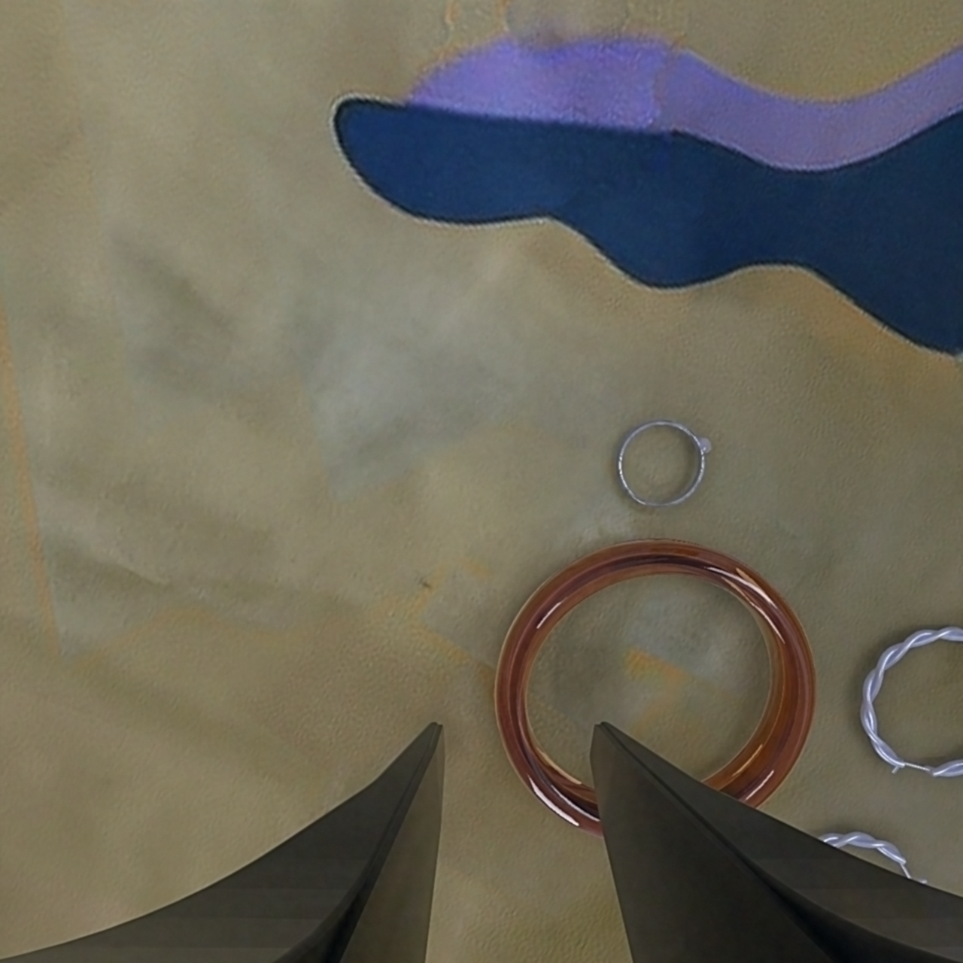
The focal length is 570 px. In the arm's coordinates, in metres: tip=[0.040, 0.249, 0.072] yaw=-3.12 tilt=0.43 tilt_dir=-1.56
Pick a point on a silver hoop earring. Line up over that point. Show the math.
Silver hoop earring: pixel (950, 767)
Where the gripper would land: (514, 705)
Offset right in the image ~ 0.110 m
Offset up in the image ~ -0.021 m
Image right, in the arm's axes = (cos(yaw), sin(yaw)) = (cos(-3.12), sin(-3.12)) = (-1.000, -0.022)
Image up, in the arm's axes = (-sin(yaw), cos(yaw)) = (0.022, -1.000)
Move = offset right * image right + offset up * image up = 0.110 * (-1.000, -0.022) + (-0.021) * (0.022, -1.000) = (-0.110, 0.019) m
Goal = tip + move = (0.040, 0.249) + (-0.110, 0.019) = (-0.070, 0.268) m
Distance to move = sqrt((-0.110)**2 + 0.019**2) = 0.112 m
Lined up to begin with (within 0.02 m)? 0.112 >= 0.02, so no
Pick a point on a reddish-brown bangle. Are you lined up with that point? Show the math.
Reddish-brown bangle: pixel (598, 572)
Where the gripper would land: (514, 705)
Offset right in the image ~ 0.019 m
Offset up in the image ~ 0.032 m
Image right, in the arm's axes = (cos(yaw), sin(yaw)) = (cos(-3.12), sin(-3.12)) = (-1.000, -0.022)
Image up, in the arm's axes = (-sin(yaw), cos(yaw)) = (0.022, -1.000)
Move = offset right * image right + offset up * image up = 0.019 * (-1.000, -0.022) + 0.032 * (0.022, -1.000) = (-0.018, -0.032) m
Goal = tip + move = (0.040, 0.249) + (-0.018, -0.032) = (0.022, 0.217) m
Distance to move = sqrt((-0.018)**2 + (-0.032)**2) = 0.037 m
Lined up (within 0.02 m)? 0.037 >= 0.02, so no
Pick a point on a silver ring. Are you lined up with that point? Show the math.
Silver ring: pixel (700, 443)
Where the gripper would land: (514, 705)
Offset right in the image ~ 0.044 m
Offset up in the image ~ 0.059 m
Image right, in the arm's axes = (cos(yaw), sin(yaw)) = (cos(-3.12), sin(-3.12)) = (-1.000, -0.022)
Image up, in the arm's axes = (-sin(yaw), cos(yaw)) = (0.022, -1.000)
Move = offset right * image right + offset up * image up = 0.044 * (-1.000, -0.022) + 0.059 * (0.022, -1.000) = (-0.043, -0.060) m
Goal = tip + move = (0.040, 0.249) + (-0.043, -0.060) = (-0.003, 0.189) m
Distance to move = sqrt((-0.043)**2 + (-0.060)**2) = 0.074 m
Lined up (within 0.02 m)? 0.074 >= 0.02, so no
